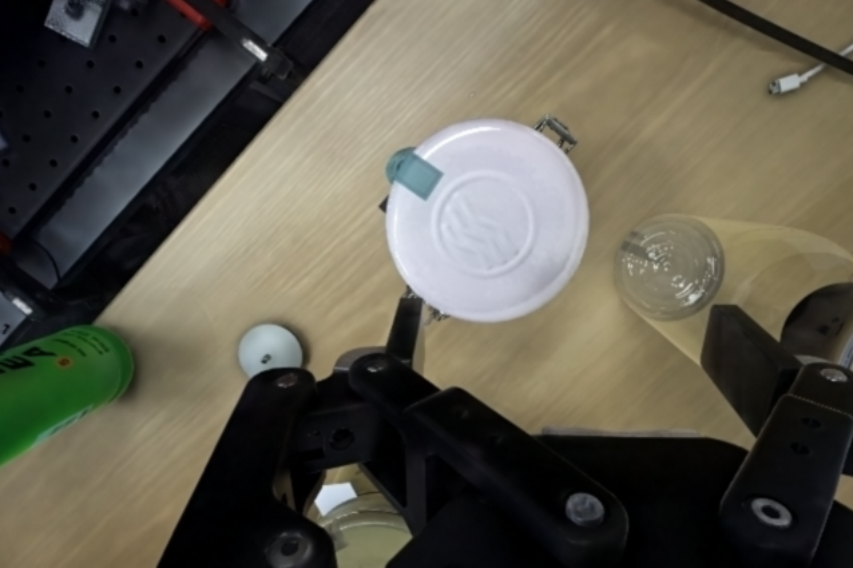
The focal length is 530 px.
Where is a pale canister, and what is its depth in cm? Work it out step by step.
Pixel: (459, 237)
Edges: (474, 119), (500, 322)
Size in the image = sqrt((500 - 474)**2 + (322 - 119)**2) = 205 px
Physical size ~ 9.2 cm
Distance from the camera = focal length * physical size / size in the image = 530 * 9.2 / 205 = 23.8 cm
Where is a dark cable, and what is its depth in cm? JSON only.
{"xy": [746, 15], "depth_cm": 36.5}
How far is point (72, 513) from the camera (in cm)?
45.1
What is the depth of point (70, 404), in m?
0.36
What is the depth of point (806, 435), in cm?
8.8
